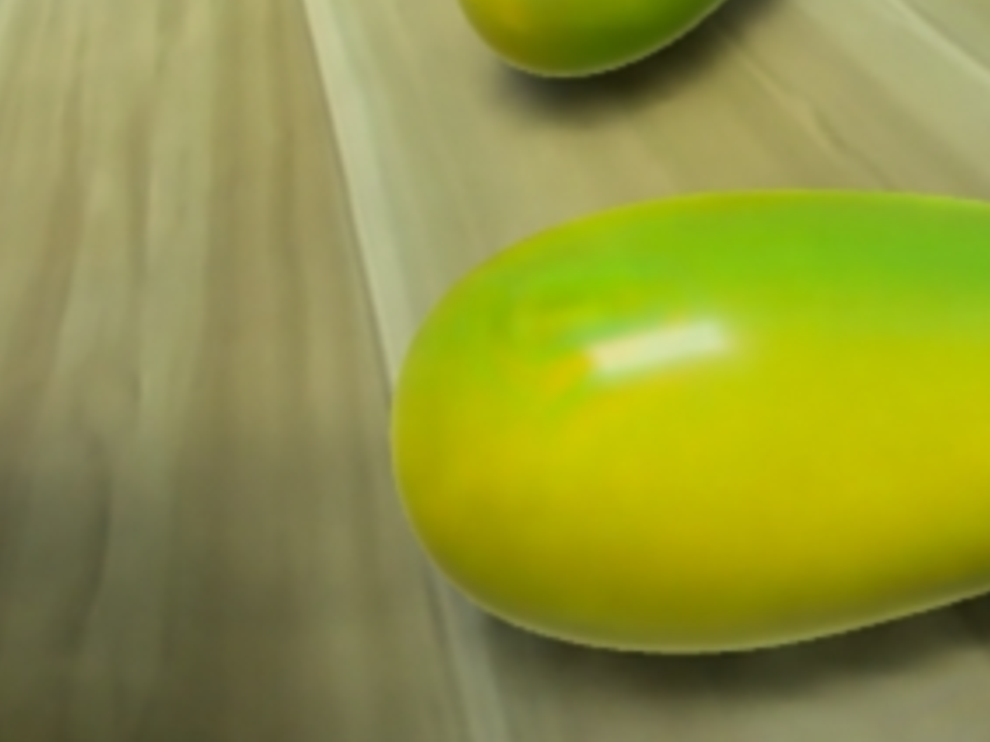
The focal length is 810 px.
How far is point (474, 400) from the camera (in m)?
0.101
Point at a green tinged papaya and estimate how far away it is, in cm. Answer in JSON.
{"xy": [652, 411], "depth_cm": 9.3}
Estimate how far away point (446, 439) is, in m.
0.103
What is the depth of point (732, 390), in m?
0.092
